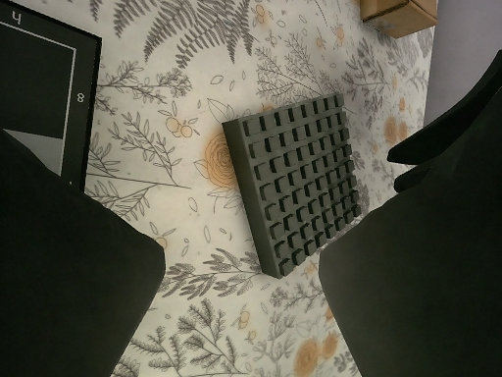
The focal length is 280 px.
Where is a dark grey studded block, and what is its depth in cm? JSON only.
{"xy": [297, 180], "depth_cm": 22.4}
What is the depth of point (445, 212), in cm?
3.9
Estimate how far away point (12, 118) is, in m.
0.10
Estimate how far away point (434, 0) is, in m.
0.34
